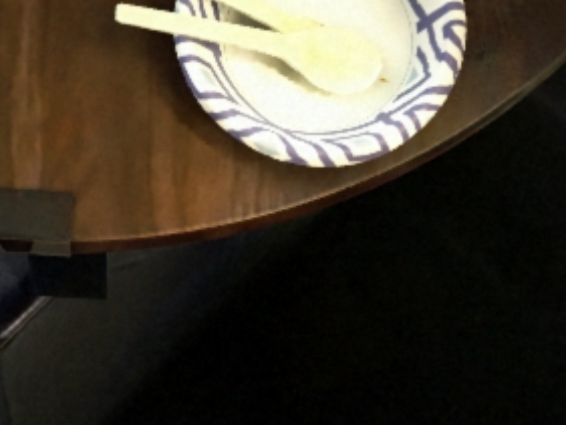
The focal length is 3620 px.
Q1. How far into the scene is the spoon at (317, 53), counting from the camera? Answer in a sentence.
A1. From where the picture was taken, the spoon at (317, 53) is about 6.2 ft away.

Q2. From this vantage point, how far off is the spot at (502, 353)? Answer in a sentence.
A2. The distance from the camera to the spot at (502, 353) is 9.7 ft.

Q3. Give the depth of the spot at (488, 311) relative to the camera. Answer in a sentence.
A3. The estimated depth of the spot at (488, 311) from the camera is 9.7 ft.

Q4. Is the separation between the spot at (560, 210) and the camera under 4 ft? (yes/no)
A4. no

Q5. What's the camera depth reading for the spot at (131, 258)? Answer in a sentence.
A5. From the lens, the spot at (131, 258) is about 8.2 ft away.

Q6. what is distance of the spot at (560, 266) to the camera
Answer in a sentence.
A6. The estimated depth of the spot at (560, 266) from the camera is 9.8 ft.

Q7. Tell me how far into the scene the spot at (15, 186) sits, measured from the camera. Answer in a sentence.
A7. Along the camera's viewing axis, the spot at (15, 186) is 6.2 ft out.

